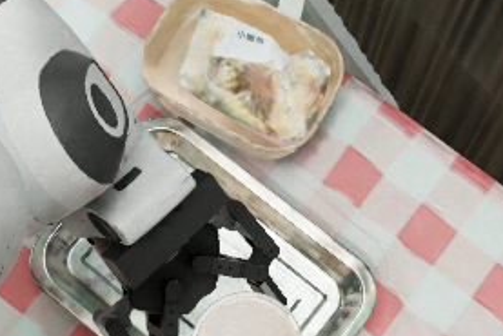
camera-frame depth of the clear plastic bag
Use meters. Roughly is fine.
The distance from the camera to the clear plastic bag comes out to 1.3 metres.

